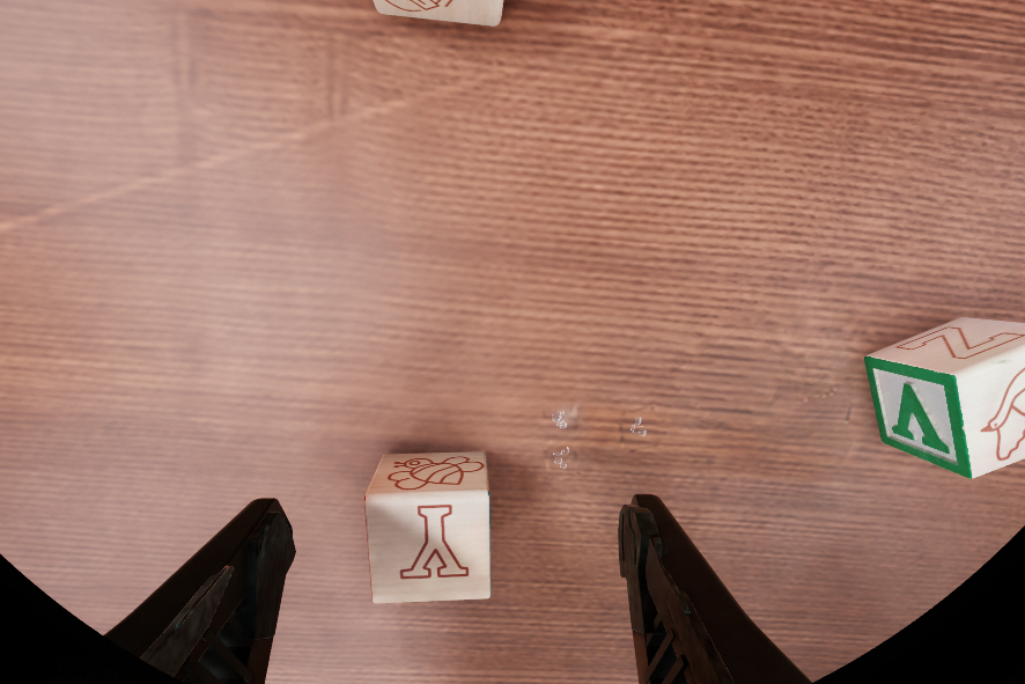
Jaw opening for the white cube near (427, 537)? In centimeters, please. I'd put it at 2.9 centimeters.
